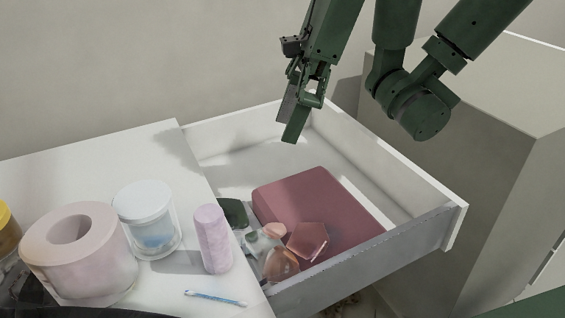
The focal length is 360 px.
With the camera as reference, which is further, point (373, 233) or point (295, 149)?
point (295, 149)

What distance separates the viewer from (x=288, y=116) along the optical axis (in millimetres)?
585

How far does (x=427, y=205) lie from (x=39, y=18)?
0.736m

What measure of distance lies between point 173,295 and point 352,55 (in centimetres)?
77.4

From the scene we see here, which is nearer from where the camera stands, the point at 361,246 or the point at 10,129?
the point at 361,246

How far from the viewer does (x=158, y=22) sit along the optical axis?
0.686m

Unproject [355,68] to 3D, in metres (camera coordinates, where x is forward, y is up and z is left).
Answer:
(1.011, 0.256, -0.207)

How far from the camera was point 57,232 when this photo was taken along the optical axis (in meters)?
0.414

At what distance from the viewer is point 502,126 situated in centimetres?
64.1

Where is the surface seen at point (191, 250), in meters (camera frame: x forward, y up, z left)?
(0.499, -0.128, 0.127)

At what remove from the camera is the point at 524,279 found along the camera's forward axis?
111.7cm

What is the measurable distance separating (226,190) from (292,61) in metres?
0.320

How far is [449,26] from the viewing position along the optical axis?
0.513 m

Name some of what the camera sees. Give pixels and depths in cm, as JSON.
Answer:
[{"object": "pale pink roll", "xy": [71, 246], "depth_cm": 38.2}, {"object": "pale pink cylinder", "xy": [212, 245], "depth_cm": 43.1}, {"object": "blue cotton swab", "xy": [246, 304], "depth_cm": 42.8}]

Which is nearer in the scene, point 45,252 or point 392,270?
point 45,252

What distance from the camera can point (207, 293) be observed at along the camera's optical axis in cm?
44.6

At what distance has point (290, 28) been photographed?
33.00 inches

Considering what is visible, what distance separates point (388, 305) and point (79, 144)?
103.6 centimetres
